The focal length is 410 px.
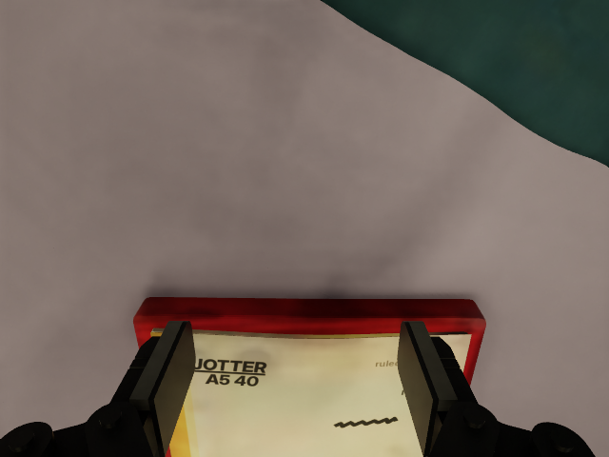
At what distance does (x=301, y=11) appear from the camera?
5.81 inches

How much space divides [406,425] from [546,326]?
0.087m

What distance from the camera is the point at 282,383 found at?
20.2 centimetres

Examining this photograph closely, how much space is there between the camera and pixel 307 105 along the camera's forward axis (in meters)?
0.163

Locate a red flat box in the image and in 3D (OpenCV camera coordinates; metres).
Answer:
(442,313), at (0.063, 0.039, 0.190)

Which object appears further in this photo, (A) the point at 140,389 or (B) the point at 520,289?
(B) the point at 520,289

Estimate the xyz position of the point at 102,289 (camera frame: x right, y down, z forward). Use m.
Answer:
(-0.099, 0.030, 0.202)

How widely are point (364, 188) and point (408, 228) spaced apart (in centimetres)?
2.8

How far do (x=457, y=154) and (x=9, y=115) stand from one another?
0.597 ft

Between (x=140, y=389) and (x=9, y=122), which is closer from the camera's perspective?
(x=140, y=389)

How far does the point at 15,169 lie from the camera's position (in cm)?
17.6

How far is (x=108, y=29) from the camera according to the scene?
151 millimetres

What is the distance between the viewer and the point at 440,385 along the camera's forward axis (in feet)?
0.375

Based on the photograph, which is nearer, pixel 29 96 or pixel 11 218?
pixel 29 96

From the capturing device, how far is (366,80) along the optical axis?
0.158 metres

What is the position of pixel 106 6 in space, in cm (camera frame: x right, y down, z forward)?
(-7.1, -7.9, 14.8)

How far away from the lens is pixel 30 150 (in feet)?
0.565

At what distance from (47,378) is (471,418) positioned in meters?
0.224
